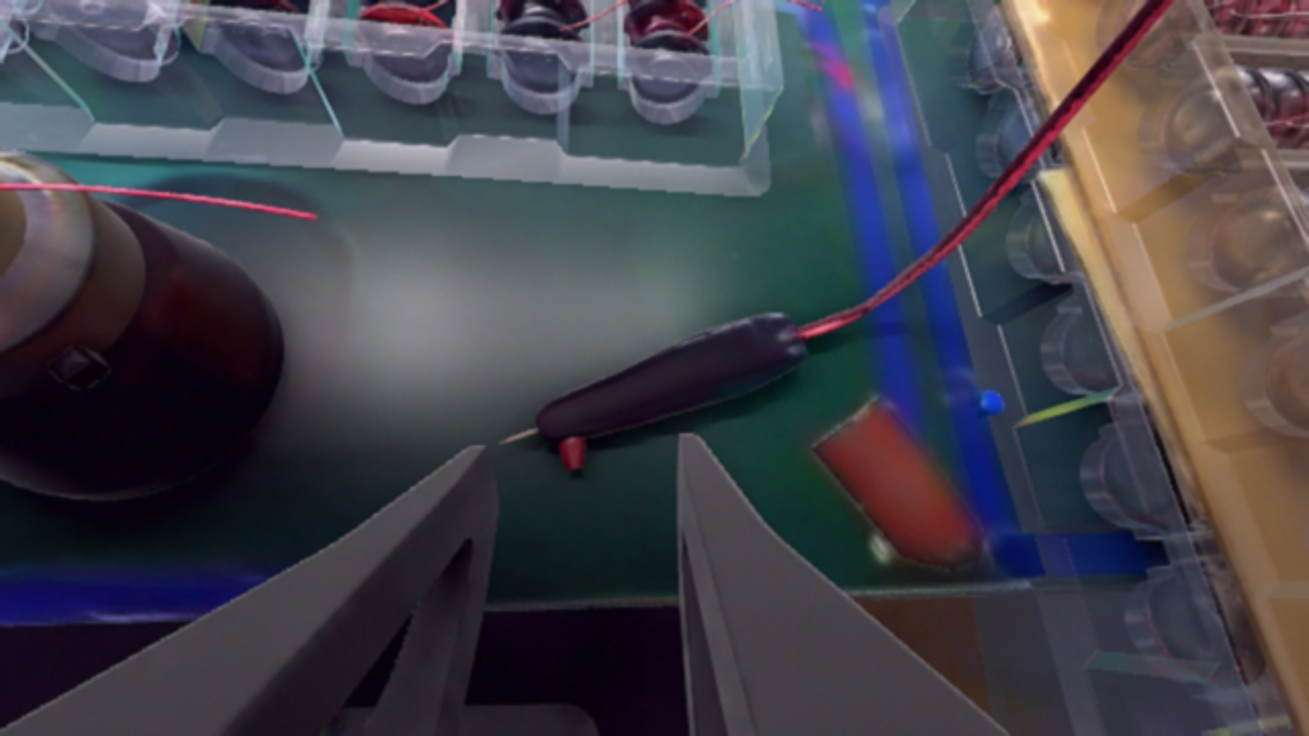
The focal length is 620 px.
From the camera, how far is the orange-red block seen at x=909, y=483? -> approximately 0.253m
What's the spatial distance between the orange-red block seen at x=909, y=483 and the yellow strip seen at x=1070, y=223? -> approximately 0.124m
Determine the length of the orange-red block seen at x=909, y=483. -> approximately 0.072m
